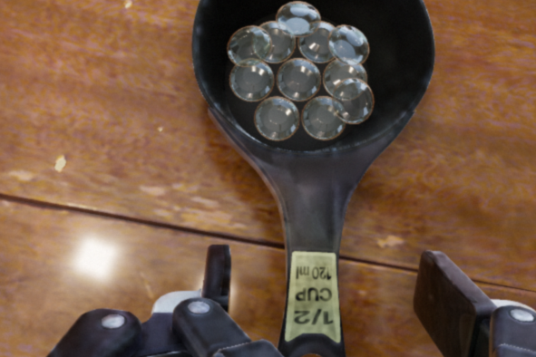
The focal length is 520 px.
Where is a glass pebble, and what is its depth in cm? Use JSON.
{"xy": [254, 79], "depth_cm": 20.0}
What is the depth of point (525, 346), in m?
0.106
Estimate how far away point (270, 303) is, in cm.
19.4
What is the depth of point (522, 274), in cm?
20.0
